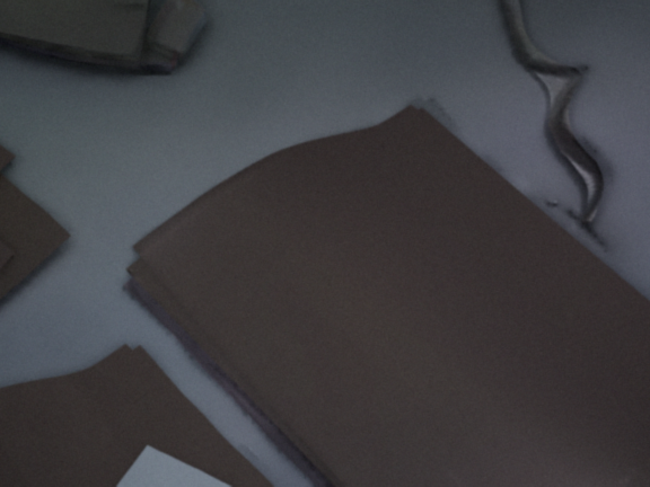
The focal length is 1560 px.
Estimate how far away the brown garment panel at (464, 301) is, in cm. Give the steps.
Real span ≈ 36.1 cm
Edge pixels: (309, 446), (553, 219)
Span in pixels = √((553 − 309)² + (446 − 219)²) = 333 px
Distance = focal length × real span ÷ span in pixels = 1560 × 36.1 ÷ 333 = 169.1 cm
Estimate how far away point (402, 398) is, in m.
1.586
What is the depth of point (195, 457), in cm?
157.7
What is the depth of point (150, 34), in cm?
179.1
